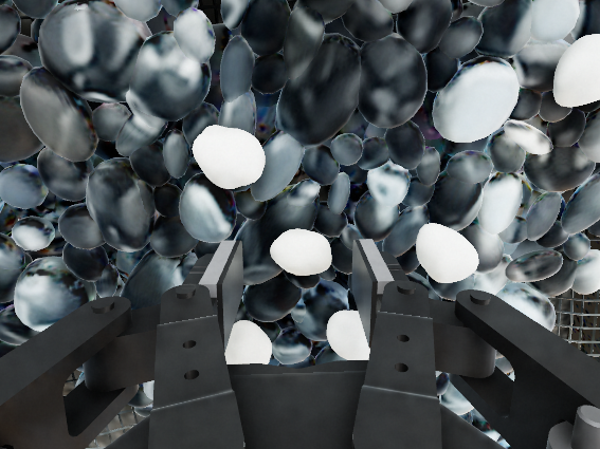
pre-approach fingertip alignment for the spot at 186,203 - Left 0.041 m, then up 0.023 m
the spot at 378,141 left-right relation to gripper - Right
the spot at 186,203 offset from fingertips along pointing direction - 0.011 m
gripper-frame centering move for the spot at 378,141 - Right 0.032 m, then up 0.045 m
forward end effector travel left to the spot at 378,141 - 0.016 m
